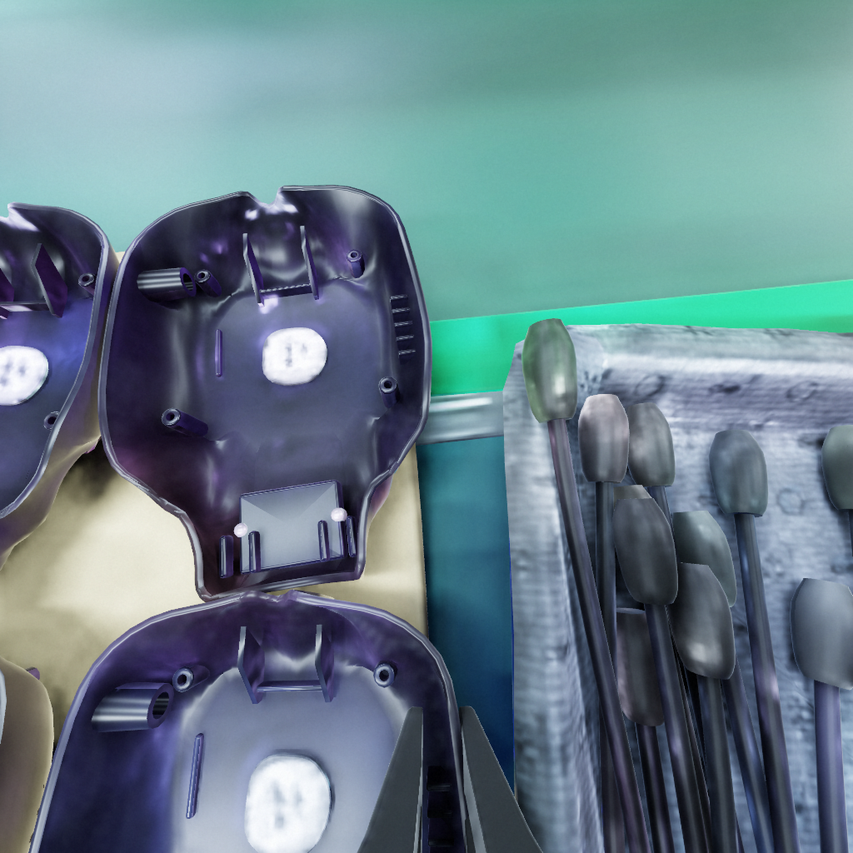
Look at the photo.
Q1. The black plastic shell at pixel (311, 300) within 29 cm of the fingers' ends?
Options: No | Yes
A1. Yes

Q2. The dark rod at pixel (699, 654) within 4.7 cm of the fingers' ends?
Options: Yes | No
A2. No

